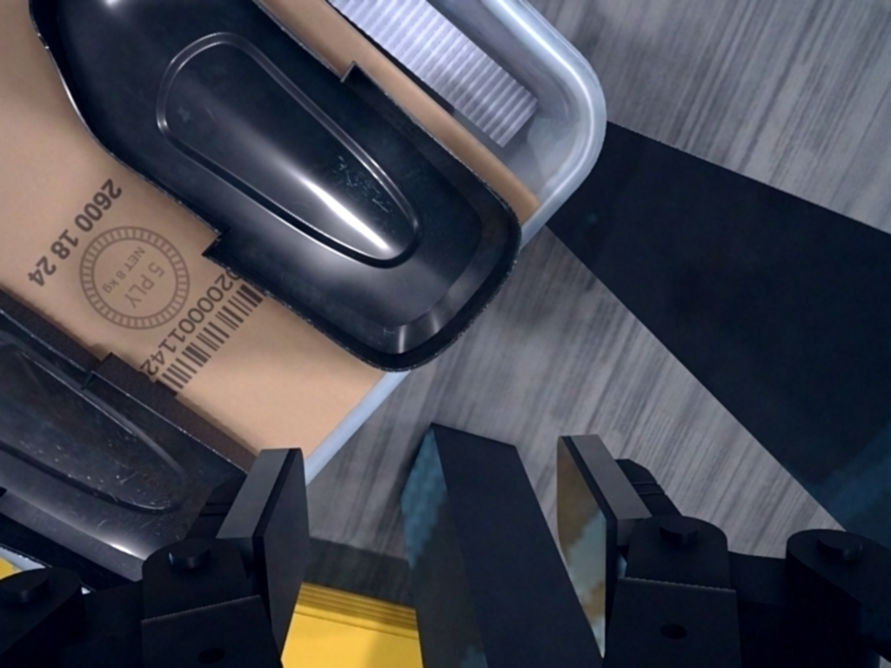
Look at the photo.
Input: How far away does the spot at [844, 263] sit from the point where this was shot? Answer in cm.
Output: Somewhere near 47.8 cm.
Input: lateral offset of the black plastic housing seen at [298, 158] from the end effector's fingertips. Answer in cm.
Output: Just about 7.4 cm left.
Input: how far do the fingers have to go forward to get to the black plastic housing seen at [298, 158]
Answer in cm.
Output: 40.1 cm.
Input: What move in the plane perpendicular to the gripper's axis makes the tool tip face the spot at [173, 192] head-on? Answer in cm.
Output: Needs 14.9 cm left and 2.9 cm up to point at the spot at [173, 192].
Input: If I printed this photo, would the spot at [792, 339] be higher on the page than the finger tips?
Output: Yes.
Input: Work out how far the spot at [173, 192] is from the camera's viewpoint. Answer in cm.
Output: Close to 51.1 cm.
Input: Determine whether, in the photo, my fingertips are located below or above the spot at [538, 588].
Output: In the photo, the fingertips are above the spot at [538, 588].
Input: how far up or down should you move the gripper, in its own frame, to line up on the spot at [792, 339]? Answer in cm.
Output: The gripper's vertical error to the spot at [792, 339], expressed in its own frame, is 5.7 cm down.
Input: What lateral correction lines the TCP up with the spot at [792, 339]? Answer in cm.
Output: Should be 22.5 cm right.
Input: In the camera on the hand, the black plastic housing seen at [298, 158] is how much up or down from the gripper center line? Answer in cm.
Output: Target offset 4.9 cm up.
